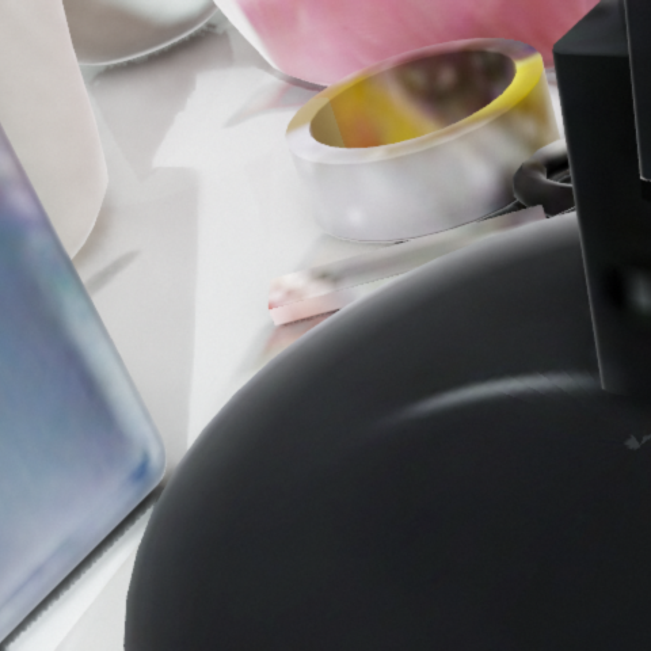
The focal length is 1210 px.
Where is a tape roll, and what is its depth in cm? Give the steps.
Location: (399, 170)
Edges: (299, 177), (553, 105)
Size in pixels = √((553 - 299)² + (177 - 105)²) = 264 px
Physical size ≈ 6.7 cm
Distance from the camera = focal length · physical size / size in pixels = 1210 · 6.7 / 264 = 30.7 cm
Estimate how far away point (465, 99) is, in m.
0.346
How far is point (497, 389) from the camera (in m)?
0.189
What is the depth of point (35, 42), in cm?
32.7
